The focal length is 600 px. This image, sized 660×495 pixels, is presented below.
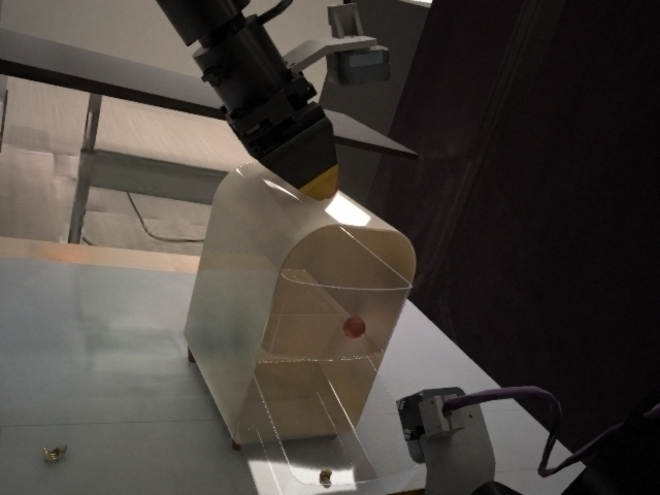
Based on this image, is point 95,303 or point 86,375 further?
point 95,303

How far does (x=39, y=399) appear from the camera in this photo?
48.7cm

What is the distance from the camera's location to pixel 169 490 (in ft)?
1.44

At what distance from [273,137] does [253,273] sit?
0.11 metres

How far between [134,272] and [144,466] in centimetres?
33.9

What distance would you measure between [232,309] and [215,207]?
0.10 metres

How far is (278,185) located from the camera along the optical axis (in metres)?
0.50

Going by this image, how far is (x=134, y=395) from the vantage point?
52.7cm

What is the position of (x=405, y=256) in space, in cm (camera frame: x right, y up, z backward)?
(6.3, -0.7, -49.8)

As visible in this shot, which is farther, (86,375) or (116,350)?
(116,350)

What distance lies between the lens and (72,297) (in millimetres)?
649

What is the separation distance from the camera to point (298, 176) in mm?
448

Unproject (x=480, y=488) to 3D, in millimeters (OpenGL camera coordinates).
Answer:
(63, -102, -253)

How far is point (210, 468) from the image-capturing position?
47.2 centimetres

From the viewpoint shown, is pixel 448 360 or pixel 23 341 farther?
pixel 448 360

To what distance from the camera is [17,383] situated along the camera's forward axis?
49.7cm

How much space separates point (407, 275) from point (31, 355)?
34.3cm
